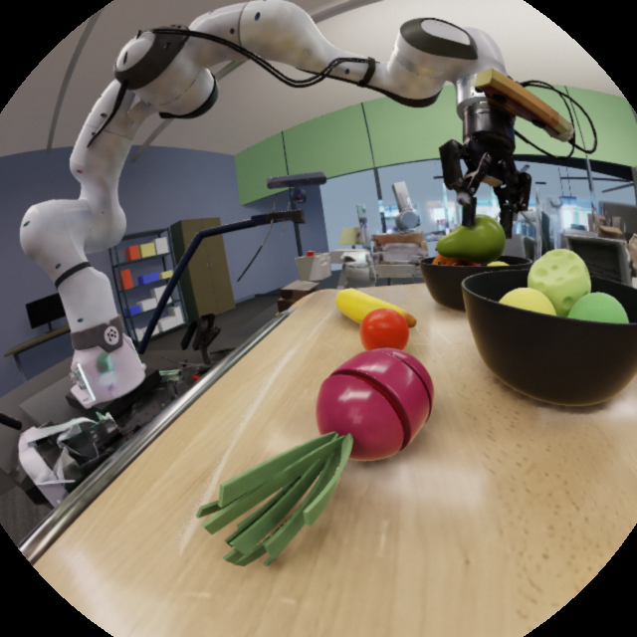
[request] How much farther away does the green fruit at <474, 244> sit than pixel <340, 375> in meters? Answer in a sentence.
[reply] I'd say 0.150 meters.
[request] distance from camera to pixel <304, 384> in meters? Tell me briefly.
[reply] 0.202 meters, roughly.
[request] Estimate the real-world distance between the red onion at <345, 427> and the green fruit at <474, 244>. Use meters. Answer in a sentence.
[reply] It's about 0.272 meters.
